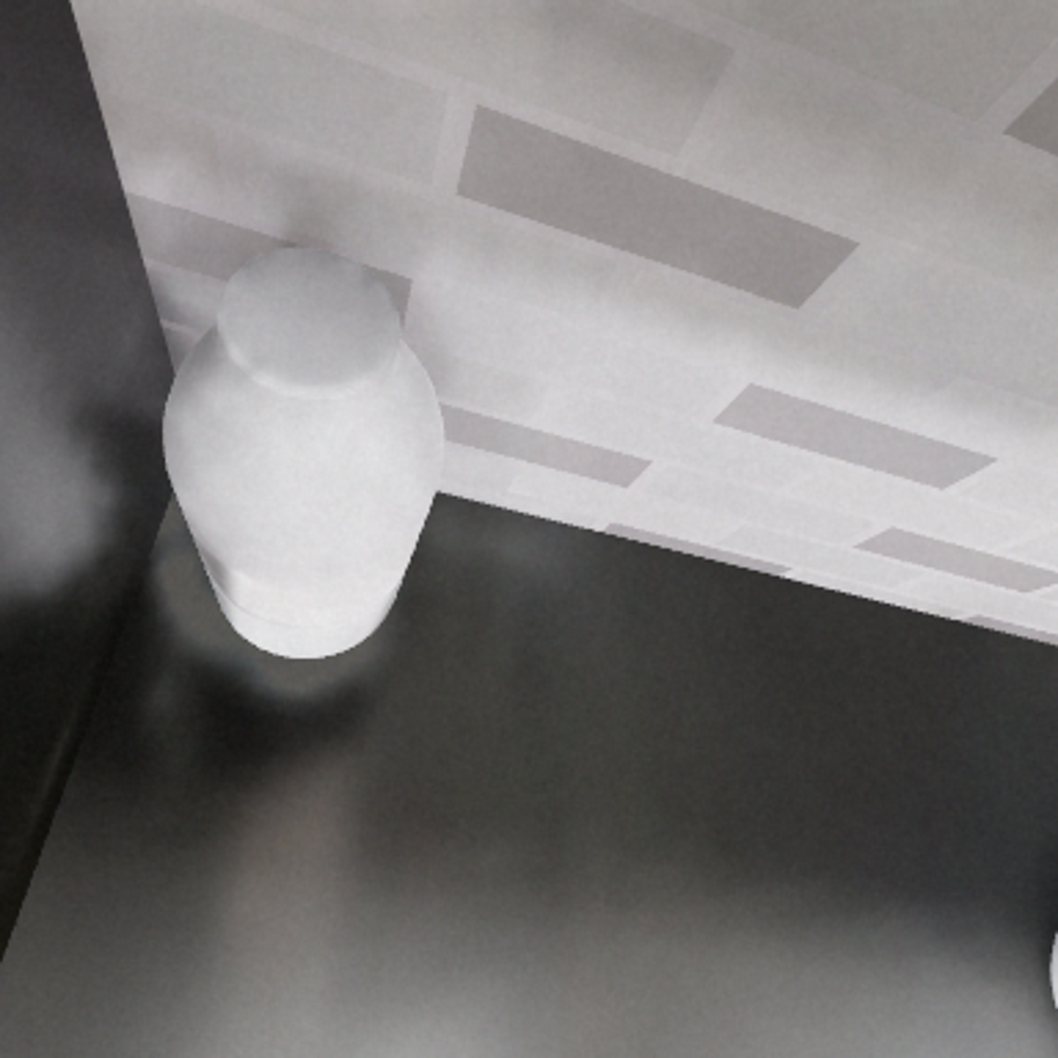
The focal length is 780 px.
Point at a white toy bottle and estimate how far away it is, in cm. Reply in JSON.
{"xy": [301, 348], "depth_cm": 6.9}
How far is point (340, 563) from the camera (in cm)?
8.9
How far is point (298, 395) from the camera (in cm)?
6.8
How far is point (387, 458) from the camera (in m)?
0.081
